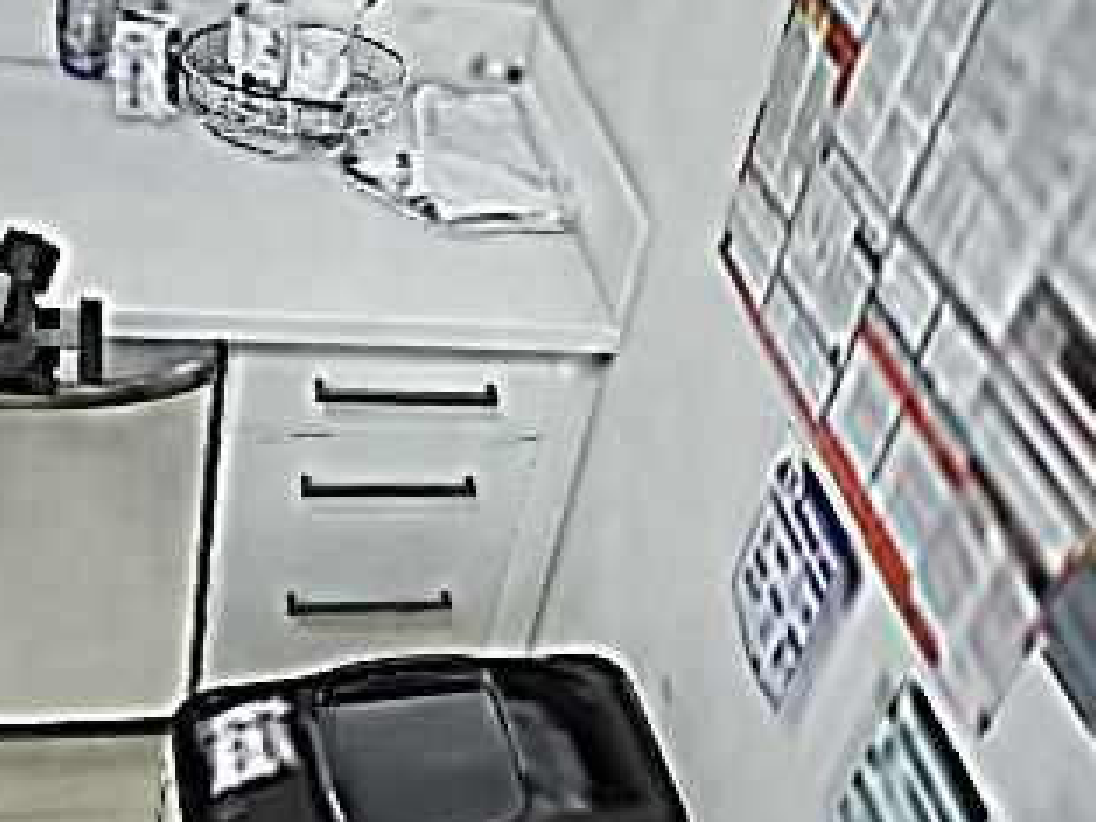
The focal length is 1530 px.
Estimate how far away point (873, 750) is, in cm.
131.1
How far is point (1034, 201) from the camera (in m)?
1.099
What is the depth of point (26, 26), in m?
2.189
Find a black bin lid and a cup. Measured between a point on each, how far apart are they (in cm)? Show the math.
Black bin lid: at (576, 736), depth ≈ 167.6 cm
Cup: at (274, 29), depth ≈ 209.3 cm
Difference in the image plane ≈ 97.4 cm
Depth difference = 209.3 - 167.6 = 41.7 cm
Total distance = √(difference in the image plane² + depth difference²) = √(97.4² + 41.7²) = 106.0 cm
